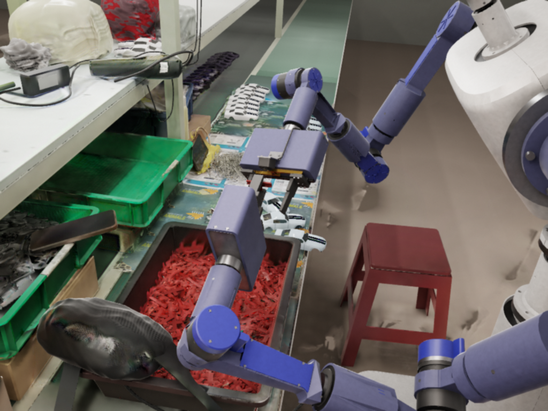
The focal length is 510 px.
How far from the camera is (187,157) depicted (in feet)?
4.773

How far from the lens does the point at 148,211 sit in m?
1.219

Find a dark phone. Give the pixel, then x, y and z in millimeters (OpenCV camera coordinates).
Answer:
(61,235), at (-400, 57, 967)

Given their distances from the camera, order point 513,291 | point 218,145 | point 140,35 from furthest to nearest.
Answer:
point 513,291 > point 218,145 > point 140,35

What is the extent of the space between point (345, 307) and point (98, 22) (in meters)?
1.465

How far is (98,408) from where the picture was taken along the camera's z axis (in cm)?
85.5

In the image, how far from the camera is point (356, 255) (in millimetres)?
2036

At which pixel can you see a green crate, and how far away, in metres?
[12, 341], 0.803 metres

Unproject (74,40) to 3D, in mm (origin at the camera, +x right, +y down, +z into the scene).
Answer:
(-485, -400, 1243)

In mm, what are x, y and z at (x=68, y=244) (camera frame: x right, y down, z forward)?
(-383, 72, 955)

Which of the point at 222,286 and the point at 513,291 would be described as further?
the point at 513,291

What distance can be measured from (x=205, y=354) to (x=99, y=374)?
0.268m

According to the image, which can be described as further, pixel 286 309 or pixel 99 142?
pixel 99 142

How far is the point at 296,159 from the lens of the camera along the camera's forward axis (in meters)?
0.919

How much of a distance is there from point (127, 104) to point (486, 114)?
0.817 meters

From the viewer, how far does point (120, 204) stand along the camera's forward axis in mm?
1179

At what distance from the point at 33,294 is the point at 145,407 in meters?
0.267

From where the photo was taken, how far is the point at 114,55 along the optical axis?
1372mm

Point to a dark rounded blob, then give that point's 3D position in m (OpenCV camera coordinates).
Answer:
[83, 332], at (-0.283, 0.188, 0.760)

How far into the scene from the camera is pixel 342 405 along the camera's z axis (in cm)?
62.8

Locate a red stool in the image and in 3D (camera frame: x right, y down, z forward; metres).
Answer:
(411, 253), at (0.480, 0.169, 1.785)
